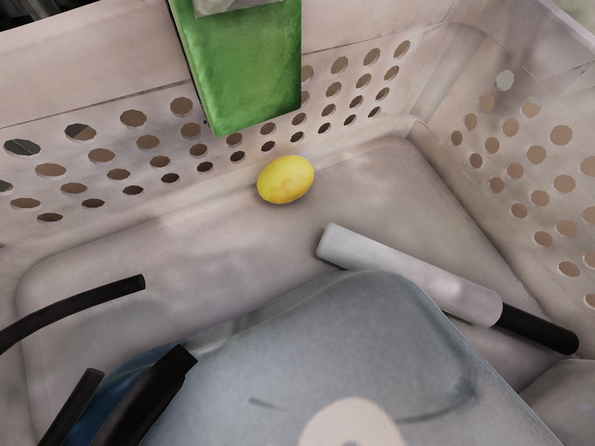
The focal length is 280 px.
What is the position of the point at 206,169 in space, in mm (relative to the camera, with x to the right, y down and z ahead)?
(-44, -26, 133)

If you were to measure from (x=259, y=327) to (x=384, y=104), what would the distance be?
11.0 centimetres

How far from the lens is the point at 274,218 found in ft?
0.41

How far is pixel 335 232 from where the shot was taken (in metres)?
0.11

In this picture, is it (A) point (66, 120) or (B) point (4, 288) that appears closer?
(A) point (66, 120)

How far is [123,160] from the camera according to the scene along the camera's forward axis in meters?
0.09

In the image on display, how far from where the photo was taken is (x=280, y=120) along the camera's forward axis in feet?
0.35

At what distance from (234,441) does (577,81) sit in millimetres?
138

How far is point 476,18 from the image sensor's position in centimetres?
10.3

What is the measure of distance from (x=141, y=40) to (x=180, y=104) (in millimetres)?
89

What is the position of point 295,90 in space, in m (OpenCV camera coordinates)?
(0.000, -0.032, 0.067)

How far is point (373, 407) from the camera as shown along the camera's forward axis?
0.06 m

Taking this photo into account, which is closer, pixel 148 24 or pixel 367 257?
pixel 148 24

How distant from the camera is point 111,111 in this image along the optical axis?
75 millimetres

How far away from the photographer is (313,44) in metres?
0.09

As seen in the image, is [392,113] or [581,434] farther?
[392,113]

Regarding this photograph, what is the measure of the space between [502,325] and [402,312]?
65 mm
